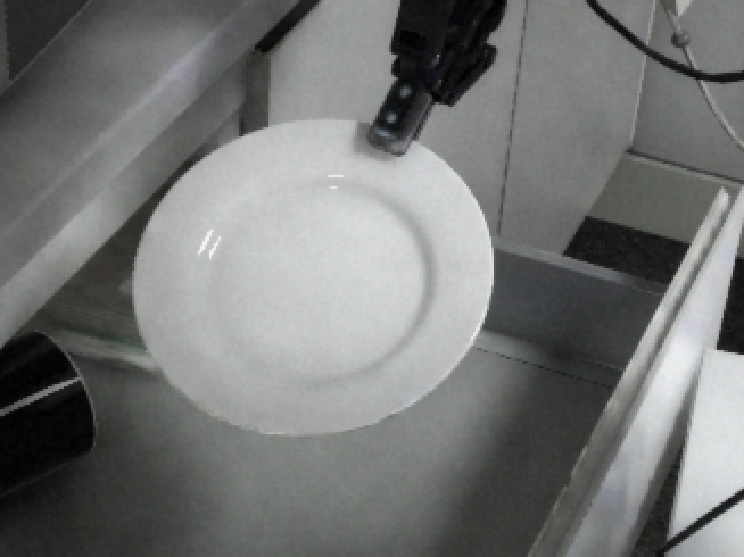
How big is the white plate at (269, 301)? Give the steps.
Physical size: about 18.8 cm
Edges: (132, 277), (493, 277)
Size in the image = 493 - 132 = 361 px
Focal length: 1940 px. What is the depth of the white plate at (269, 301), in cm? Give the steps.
Depth = focal length * physical size / size in the image = 1940 * 18.8 / 361 = 101.0 cm
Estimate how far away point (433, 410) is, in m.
1.21
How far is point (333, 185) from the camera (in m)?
1.03
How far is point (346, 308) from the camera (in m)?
1.01
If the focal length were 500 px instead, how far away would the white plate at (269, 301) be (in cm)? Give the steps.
Depth = focal length * physical size / size in the image = 500 * 18.8 / 361 = 26.0 cm
